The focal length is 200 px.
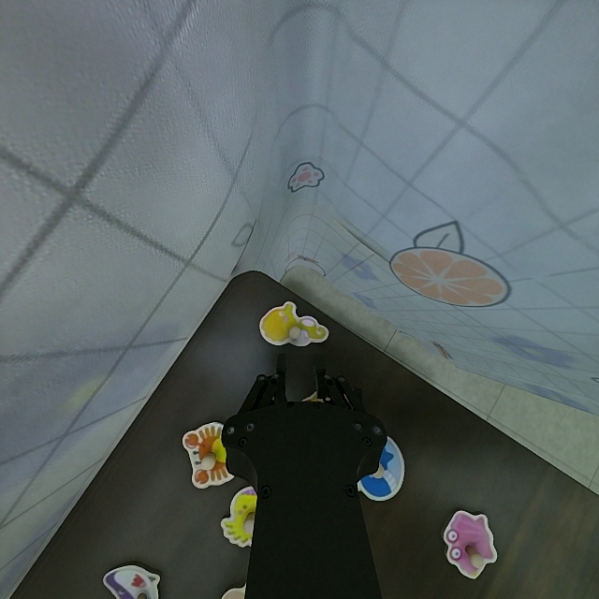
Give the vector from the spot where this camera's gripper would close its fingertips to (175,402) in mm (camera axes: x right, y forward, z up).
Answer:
(-125, 26, -48)

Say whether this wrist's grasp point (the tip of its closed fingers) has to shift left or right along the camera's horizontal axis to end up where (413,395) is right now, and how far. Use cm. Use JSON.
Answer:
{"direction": "right", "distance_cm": 12.1}

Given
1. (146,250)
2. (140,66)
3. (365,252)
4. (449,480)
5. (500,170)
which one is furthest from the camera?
(365,252)

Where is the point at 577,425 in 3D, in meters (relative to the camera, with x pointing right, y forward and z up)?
(1.372, 0.988, -0.622)

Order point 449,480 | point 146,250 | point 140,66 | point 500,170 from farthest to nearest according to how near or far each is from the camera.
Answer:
point 449,480 > point 500,170 > point 146,250 > point 140,66

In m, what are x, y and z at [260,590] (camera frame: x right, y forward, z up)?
(-0.012, 0.062, -0.091)

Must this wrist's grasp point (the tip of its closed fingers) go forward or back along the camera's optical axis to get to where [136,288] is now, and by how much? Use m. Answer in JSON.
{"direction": "back", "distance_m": 0.060}

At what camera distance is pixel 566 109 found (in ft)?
0.404

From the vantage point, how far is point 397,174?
0.755 ft

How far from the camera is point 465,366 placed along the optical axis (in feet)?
2.597

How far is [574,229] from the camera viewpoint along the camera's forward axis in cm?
17.1

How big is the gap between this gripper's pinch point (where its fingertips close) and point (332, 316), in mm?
800

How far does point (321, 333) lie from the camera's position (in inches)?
8.22

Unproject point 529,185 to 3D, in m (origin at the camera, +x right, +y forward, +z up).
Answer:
(0.189, 0.164, 0.094)

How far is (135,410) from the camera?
0.645ft

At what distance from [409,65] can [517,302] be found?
1.058 ft

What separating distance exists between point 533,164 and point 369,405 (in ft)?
0.808

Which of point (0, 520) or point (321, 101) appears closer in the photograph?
point (0, 520)

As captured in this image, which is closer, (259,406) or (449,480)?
(259,406)

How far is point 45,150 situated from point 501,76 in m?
0.240

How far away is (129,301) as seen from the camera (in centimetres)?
11.7

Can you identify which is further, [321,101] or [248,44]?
[321,101]

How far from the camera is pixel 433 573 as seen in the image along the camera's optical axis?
8.04 inches

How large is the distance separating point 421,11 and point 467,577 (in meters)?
0.488

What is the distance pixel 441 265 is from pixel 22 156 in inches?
15.51

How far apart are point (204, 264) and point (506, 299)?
403 mm

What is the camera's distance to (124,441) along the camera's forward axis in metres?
0.197
